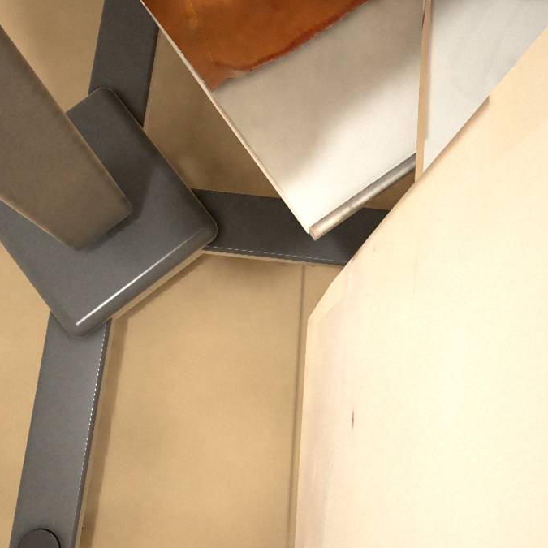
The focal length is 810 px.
depth order the spot at 96,142 vs the spot at 79,76 - farther = the spot at 79,76
the spot at 286,209/the spot at 201,13 closer to camera = the spot at 201,13
the spot at 189,233 depth estimate = 113.3 centimetres
the spot at 269,213 depth from viewpoint = 116.4 centimetres
the spot at 58,351 z distance from camera = 113.3 centimetres
distance the spot at 58,351 to the spot at 269,213 = 35.6 centimetres
